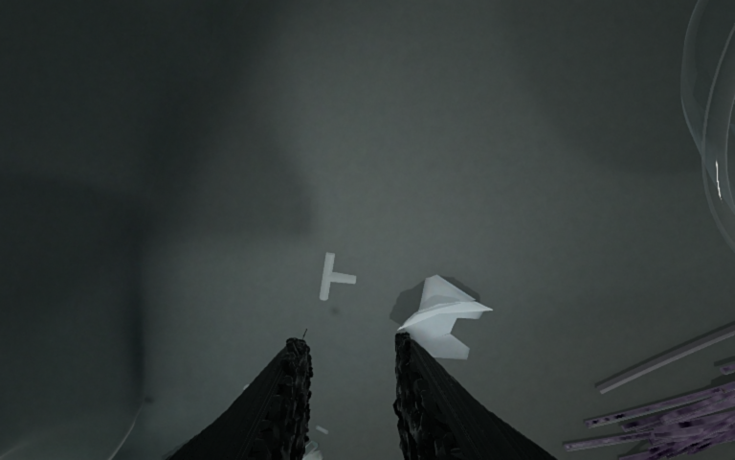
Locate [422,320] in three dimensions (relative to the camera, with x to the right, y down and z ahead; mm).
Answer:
(21, 35, 149)

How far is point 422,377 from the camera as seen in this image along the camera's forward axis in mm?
71

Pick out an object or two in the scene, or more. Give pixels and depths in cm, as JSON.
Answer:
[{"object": "long thin rod", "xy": [689, 348], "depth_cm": 16.3}, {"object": "white paper scrap", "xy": [425, 321], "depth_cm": 15.0}, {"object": "small t-shape", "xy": [333, 277], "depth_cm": 14.0}]

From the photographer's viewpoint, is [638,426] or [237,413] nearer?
[237,413]

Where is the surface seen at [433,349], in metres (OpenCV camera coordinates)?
(0.026, 0.048, 0.156)

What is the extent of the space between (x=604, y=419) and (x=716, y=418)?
0.05 meters

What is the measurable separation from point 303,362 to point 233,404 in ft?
0.08

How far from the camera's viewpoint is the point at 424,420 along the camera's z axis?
0.06 meters

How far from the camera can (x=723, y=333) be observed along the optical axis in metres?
0.16

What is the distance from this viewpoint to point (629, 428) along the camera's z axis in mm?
182

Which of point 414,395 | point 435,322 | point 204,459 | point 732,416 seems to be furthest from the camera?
point 732,416

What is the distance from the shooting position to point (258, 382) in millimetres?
69

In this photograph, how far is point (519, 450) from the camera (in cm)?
4.9

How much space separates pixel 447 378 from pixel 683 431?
0.18m

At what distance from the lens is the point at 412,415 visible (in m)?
0.07

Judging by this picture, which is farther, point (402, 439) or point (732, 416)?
point (732, 416)

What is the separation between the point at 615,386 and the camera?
169mm
